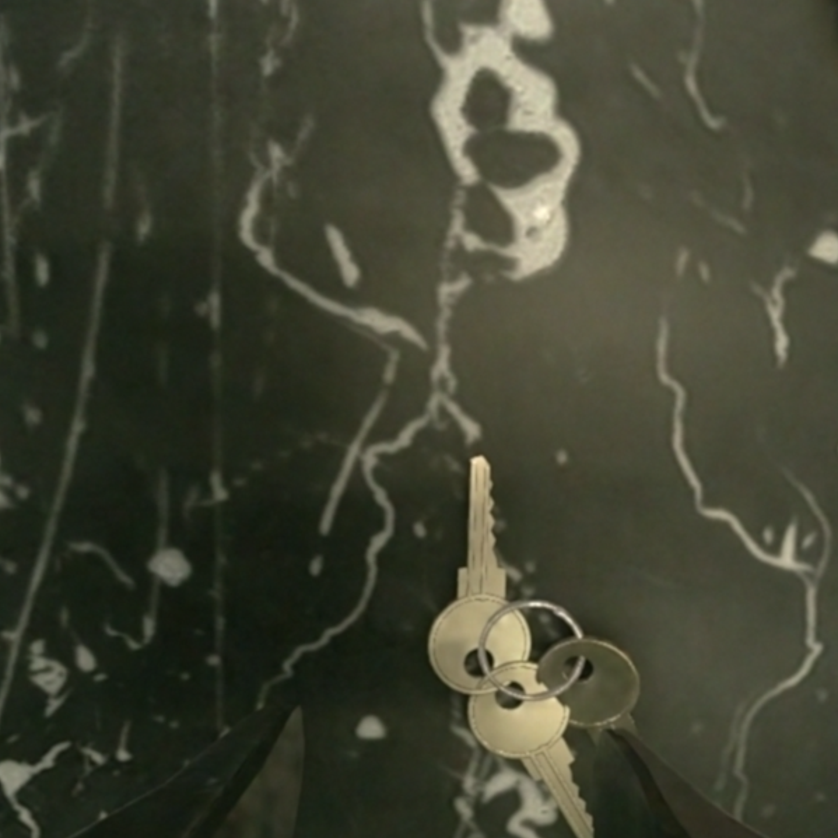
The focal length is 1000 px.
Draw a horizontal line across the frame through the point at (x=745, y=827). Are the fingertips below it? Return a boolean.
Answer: False.
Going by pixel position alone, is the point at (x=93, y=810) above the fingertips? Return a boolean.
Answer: False.
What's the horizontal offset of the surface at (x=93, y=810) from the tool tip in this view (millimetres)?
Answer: 68 millimetres left.
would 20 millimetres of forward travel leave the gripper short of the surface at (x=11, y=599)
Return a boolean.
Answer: True
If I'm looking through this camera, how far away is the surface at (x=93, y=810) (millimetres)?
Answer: 189 millimetres.
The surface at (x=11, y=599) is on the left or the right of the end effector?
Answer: Left.
